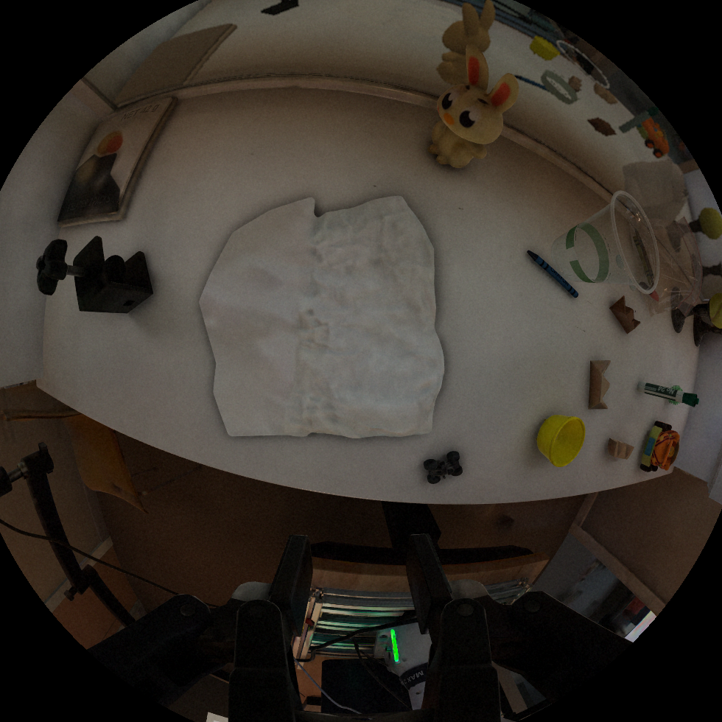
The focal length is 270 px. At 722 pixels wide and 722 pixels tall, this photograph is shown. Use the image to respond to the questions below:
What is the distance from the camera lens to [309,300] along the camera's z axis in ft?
0.737

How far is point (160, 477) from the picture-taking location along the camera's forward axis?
110.7cm

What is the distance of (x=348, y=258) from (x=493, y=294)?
0.143 metres

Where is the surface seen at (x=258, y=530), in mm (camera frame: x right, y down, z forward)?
(-540, 896, 1175)

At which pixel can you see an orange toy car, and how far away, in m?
(645, 465), 0.276 m

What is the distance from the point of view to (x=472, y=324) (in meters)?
0.242

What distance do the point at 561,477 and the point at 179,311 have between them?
499 millimetres

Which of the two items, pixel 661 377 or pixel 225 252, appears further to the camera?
pixel 661 377

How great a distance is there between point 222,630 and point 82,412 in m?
0.380

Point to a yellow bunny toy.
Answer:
(457, 141)

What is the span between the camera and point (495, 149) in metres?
0.222

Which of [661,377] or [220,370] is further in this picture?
[661,377]

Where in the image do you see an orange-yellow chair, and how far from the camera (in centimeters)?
(104, 454), 63.0 centimeters

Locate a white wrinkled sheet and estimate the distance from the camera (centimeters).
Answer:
(345, 294), 22.5 centimeters

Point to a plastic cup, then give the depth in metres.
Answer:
(628,256), 0.171 metres

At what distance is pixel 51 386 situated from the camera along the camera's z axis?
210 mm

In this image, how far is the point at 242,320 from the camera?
0.724ft

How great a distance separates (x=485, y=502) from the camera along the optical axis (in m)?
0.268

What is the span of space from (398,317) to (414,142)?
0.193 meters

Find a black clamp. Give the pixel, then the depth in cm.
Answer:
(122, 286), 16.7 cm

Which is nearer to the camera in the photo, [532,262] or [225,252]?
[225,252]

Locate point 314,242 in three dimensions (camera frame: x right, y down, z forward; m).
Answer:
(-0.040, -0.103, 0.219)

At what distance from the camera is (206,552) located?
1.179 meters
